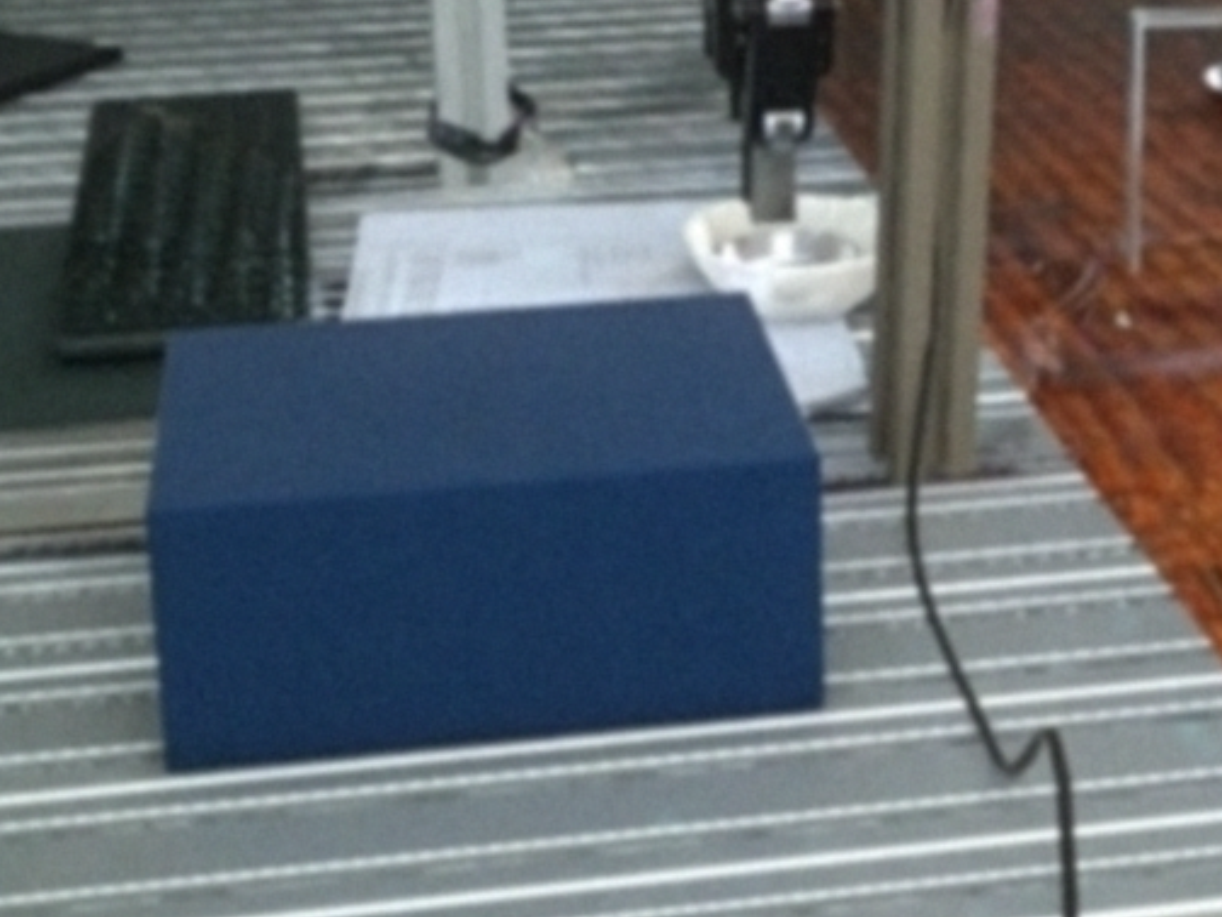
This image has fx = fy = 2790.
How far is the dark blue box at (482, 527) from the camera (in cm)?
82.3
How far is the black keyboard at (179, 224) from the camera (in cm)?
125.6
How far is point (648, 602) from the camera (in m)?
0.845
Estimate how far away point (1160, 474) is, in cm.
103.8
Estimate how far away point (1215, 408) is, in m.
1.099
